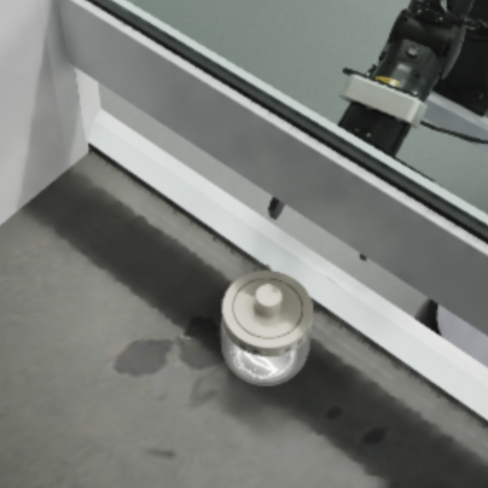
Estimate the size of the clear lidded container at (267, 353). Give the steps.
Physical size ≈ 10.3 cm
Opposite edges: (267, 269), (267, 385)
Apparent size = 385 - 269 = 116 px
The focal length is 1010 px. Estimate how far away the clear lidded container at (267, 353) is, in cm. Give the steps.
Depth = focal length * physical size / apparent size = 1010 * 10.3 / 116 = 89.7 cm
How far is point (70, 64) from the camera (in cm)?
99.2
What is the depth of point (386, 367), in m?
0.93
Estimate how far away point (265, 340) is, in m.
0.86
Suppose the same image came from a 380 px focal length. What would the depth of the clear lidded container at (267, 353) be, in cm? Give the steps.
Depth = focal length * physical size / apparent size = 380 * 10.3 / 116 = 33.7 cm
